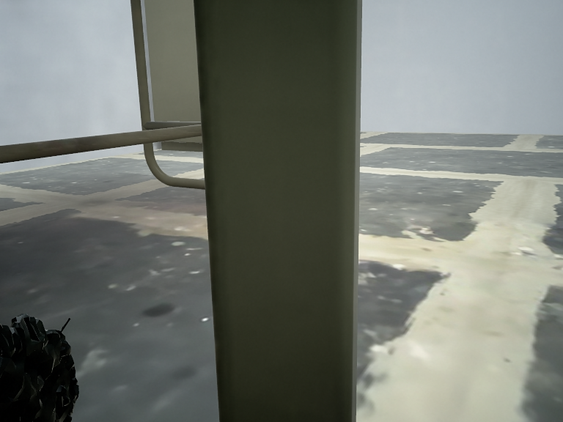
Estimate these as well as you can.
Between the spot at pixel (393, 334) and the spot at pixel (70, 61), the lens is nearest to the spot at pixel (393, 334).
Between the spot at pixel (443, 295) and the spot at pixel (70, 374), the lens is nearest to the spot at pixel (70, 374).
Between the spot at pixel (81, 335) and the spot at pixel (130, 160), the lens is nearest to the spot at pixel (81, 335).
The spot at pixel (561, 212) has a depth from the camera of 90.7 cm.
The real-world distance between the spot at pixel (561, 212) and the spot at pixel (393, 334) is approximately 62.2 cm.
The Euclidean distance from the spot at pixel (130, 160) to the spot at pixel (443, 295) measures 152.2 cm.
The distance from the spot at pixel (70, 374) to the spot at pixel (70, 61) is 193.6 cm.
